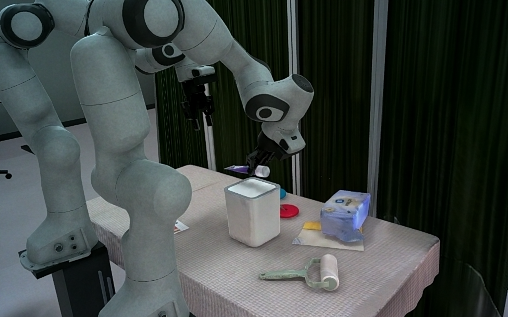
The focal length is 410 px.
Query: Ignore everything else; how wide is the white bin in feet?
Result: 0.5 ft.
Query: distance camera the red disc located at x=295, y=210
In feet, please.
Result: 4.7 ft.
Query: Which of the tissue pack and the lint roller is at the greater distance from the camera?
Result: The tissue pack.
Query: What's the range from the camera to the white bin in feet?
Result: 4.0 ft.
